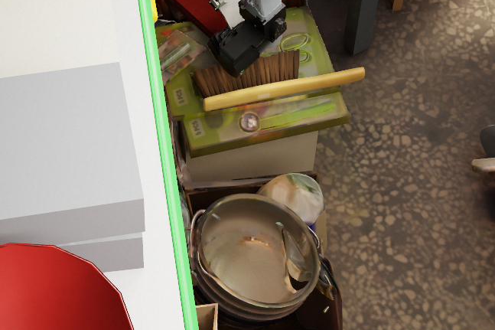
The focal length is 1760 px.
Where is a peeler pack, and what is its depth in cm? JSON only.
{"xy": [169, 50], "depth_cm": 348.3}
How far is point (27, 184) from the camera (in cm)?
171.0
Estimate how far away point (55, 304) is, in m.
1.720
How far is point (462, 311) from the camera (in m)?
3.513
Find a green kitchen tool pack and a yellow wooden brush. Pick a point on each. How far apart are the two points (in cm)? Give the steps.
Green kitchen tool pack: pixel (230, 124), depth ~ 343.2 cm
Yellow wooden brush: pixel (281, 72), depth ~ 344.3 cm
Difference across the image ~ 14.2 cm
Depth difference = 344.3 - 343.2 = 1.1 cm
Straight-line distance = sqrt(difference across the image**2 + depth difference**2) = sqrt(14.2**2 + 1.1**2) = 14.2 cm
